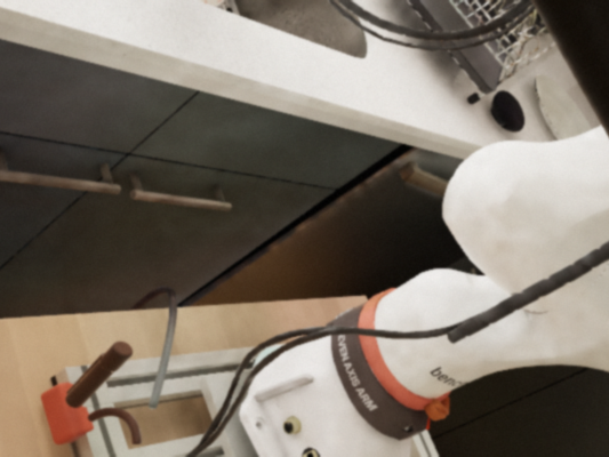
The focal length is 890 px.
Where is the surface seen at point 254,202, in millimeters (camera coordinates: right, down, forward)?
(-76, -39, 1353)

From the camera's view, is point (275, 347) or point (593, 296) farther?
point (275, 347)

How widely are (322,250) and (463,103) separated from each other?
1.221 feet

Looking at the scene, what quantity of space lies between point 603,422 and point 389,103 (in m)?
1.139

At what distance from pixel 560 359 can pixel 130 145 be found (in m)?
0.567

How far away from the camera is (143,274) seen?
1.462 meters

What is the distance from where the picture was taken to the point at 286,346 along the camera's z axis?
0.637m

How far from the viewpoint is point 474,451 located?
221.4cm

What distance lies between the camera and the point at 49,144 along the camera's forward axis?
1015mm

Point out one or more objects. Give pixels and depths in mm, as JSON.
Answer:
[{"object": "white plate", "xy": [547, 94], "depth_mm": 1779}, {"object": "dish drying rack", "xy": [487, 56], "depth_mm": 1446}, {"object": "sink stopper", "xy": [504, 113], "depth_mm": 1482}]

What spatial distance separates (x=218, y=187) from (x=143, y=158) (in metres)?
0.158

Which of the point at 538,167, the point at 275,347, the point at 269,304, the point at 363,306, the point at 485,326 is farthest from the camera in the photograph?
the point at 269,304

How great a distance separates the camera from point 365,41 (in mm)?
1324

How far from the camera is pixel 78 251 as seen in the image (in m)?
1.299

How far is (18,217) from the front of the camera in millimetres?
1145

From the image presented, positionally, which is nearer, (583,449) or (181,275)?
(181,275)

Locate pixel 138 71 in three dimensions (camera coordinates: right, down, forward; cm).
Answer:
(-16.9, -16.0, 91.0)

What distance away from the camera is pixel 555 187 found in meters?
0.709
